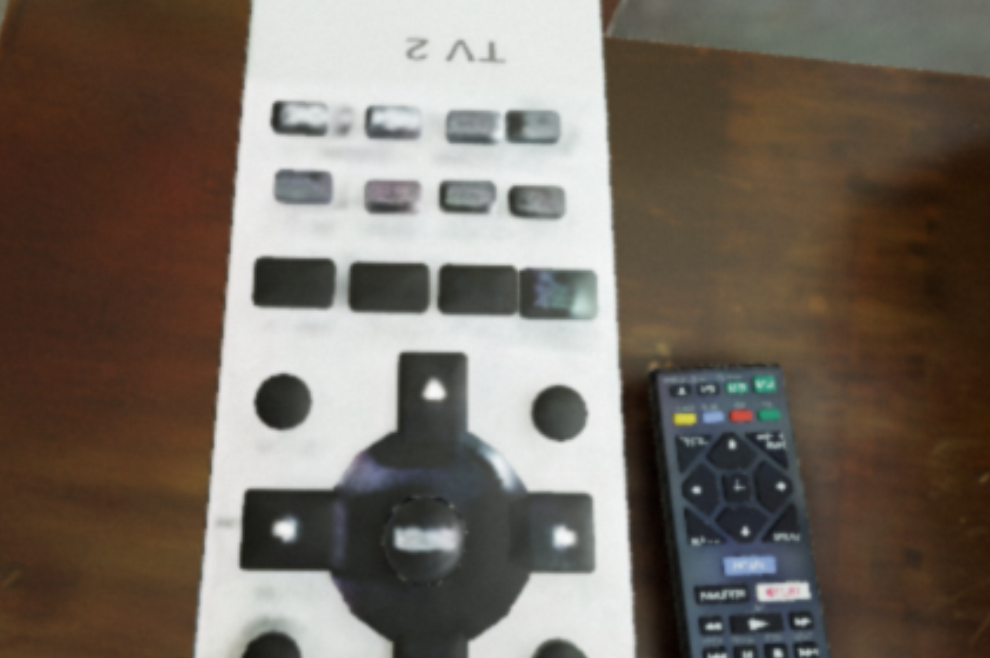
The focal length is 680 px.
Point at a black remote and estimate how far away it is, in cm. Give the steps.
Position in the image: (725, 457)
Opposite edges: (668, 599), (815, 574)
Span in the image = sqrt((815 - 668)^2 + (599 - 574)^2) = 149 px
Physical span: about 4.6 cm
Distance from the camera = focal length * physical span / span in the image = 680 * 4.6 / 149 = 21.0 cm
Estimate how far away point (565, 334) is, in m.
0.079
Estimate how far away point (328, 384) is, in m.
0.077
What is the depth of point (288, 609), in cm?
7.2
